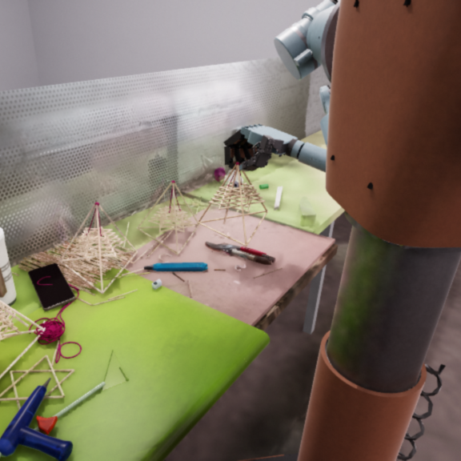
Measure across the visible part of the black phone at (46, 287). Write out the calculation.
Physical size: about 7.0 cm
Opposite edges: (36, 292), (65, 279)
Size in the image = sqrt((65 - 36)^2 + (292 - 279)^2) = 32 px
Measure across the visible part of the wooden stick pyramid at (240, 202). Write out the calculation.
Physical size: about 14.6 cm
Opposite edges: (221, 234), (252, 184)
Size in the image = sqrt((252 - 221)^2 + (234 - 184)^2) = 59 px
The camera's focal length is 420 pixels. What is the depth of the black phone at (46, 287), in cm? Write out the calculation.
Distance = focal length * physical size / size in the image = 420 * 7.0 / 32 = 91.9 cm
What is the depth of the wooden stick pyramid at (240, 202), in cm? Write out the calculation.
Distance = focal length * physical size / size in the image = 420 * 14.6 / 59 = 103.9 cm
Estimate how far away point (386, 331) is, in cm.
55.2
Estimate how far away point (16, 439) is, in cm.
61.1
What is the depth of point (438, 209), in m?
0.409
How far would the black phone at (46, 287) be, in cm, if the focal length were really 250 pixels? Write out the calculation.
Distance = focal length * physical size / size in the image = 250 * 7.0 / 32 = 54.7 cm
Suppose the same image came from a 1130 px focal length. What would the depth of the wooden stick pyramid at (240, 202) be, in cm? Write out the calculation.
Distance = focal length * physical size / size in the image = 1130 * 14.6 / 59 = 279.6 cm
